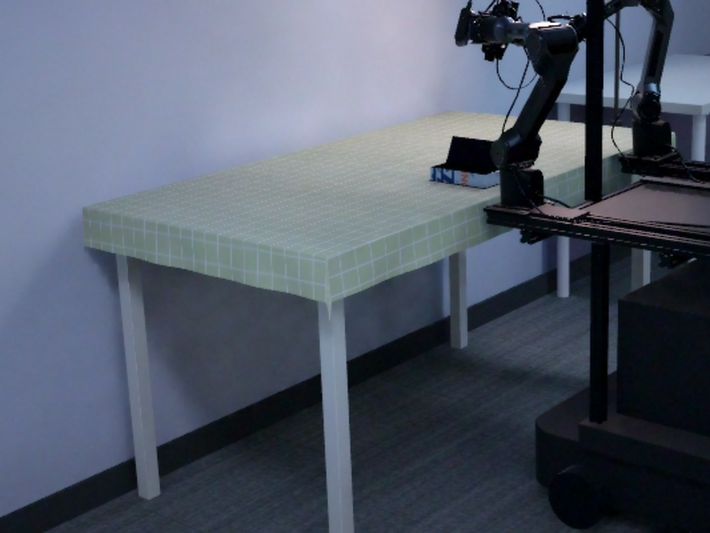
Question: From this vantage point, how far off is the point at 328,89?
Answer: 3.73 m

Question: From this vantage point, how far off is the point at 39,109?
Answer: 3.00 m

Question: From this vantage point, how far off is the point at 196,261?
Answer: 2.91 m

Question: From this vantage point, how far off is the point at 384,261?
Answer: 2.79 m

Question: From this vantage point, how far off is the point at 556,280?
Answer: 4.80 m

